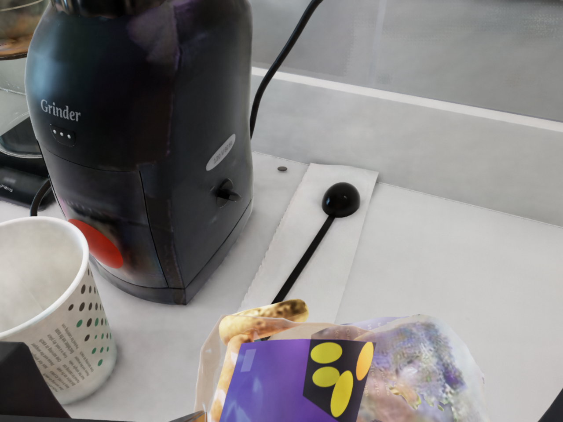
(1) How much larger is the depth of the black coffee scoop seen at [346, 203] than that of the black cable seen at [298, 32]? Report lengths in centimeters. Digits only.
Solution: 8.5
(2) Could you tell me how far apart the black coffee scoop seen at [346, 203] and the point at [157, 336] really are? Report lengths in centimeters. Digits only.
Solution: 21.9
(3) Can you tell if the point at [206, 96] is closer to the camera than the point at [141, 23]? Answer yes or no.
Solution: no
